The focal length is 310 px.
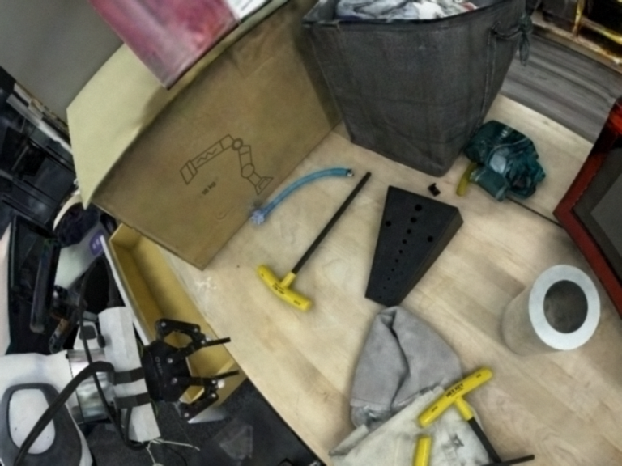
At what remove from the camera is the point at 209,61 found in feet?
1.288

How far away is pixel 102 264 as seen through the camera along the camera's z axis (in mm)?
1039

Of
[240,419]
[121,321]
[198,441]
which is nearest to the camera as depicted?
[121,321]

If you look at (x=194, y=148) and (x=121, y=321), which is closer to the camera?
(x=121, y=321)

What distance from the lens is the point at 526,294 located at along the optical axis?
309mm

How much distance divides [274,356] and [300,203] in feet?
1.011

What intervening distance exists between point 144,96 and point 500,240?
65.1 cm

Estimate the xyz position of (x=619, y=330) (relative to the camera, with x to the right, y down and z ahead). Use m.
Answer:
(0.513, 0.162, 0.318)

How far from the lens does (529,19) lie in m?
0.317

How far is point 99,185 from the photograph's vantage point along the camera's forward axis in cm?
37.8

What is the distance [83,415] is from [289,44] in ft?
2.029

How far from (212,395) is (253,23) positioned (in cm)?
53.7

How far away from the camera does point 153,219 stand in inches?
19.54

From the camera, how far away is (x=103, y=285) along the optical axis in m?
1.101

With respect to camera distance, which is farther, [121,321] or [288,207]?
[288,207]

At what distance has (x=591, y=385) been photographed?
1.011ft

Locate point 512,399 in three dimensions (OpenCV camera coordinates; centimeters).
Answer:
(30.6, 25.3, 35.8)
